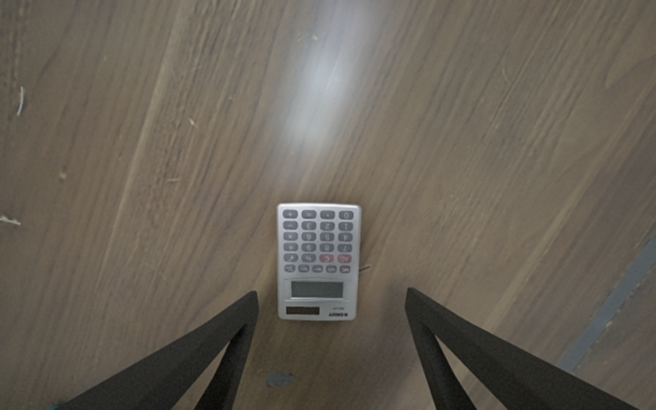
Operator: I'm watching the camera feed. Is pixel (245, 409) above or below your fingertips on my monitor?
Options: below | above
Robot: below
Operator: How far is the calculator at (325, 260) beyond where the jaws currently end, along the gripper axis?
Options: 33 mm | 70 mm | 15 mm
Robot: 33 mm
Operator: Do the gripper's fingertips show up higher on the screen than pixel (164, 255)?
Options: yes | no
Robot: no
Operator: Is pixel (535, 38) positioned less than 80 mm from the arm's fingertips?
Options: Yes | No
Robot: No
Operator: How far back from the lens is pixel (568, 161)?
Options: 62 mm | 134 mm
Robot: 134 mm
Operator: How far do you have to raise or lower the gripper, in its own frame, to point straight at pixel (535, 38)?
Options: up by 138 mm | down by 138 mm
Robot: up by 138 mm
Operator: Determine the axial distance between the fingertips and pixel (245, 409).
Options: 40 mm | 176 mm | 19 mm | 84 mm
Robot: 19 mm
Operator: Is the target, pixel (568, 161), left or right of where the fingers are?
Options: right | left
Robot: right
